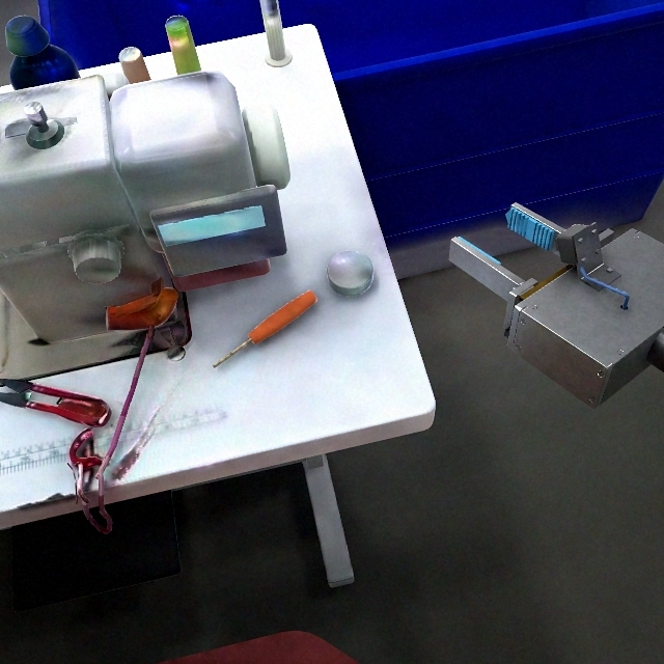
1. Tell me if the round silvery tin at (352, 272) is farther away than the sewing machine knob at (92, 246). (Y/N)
Y
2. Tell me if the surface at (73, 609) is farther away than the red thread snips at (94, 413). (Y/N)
Y
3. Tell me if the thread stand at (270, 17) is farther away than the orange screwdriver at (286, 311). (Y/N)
Y
